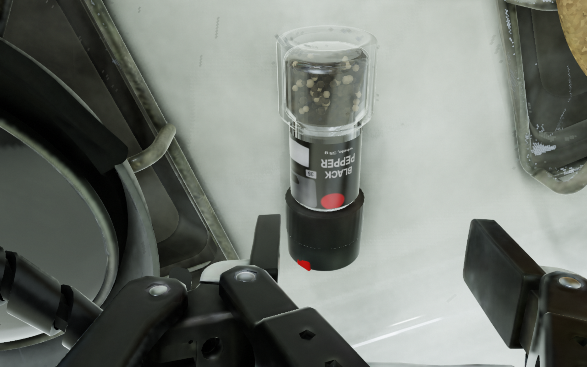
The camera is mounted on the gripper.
the grate located at x=128, y=65 position wrt fingertips	left: 9.9 centimeters, up: 4.4 centimeters, forward: 9.3 centimeters
the spice grinder located at x=313, y=86 separation from fingertips	7.7 centimeters
Euclidean distance to the spot at pixel x=575, y=197 from fingertips	20.2 centimeters
forward gap from the gripper tips along the approach axis to the spot at pixel x=396, y=193	12.6 centimeters
the spot at pixel x=396, y=193 lateral offset from jaws	right: 3.6 centimeters
sideways move to the spot at pixel x=320, y=236	left: 1.0 centimeters
